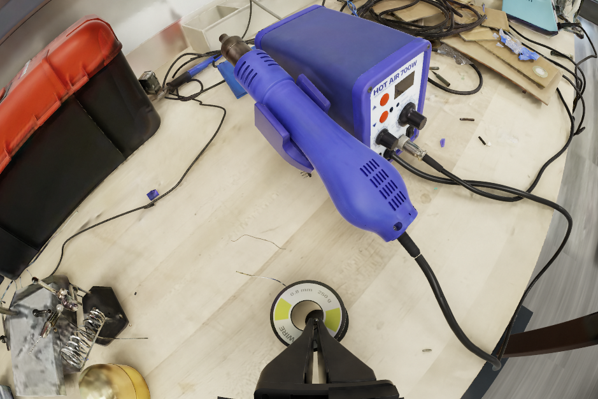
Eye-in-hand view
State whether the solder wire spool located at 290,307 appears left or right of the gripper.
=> left
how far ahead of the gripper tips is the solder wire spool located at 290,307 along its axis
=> around 1.3 cm
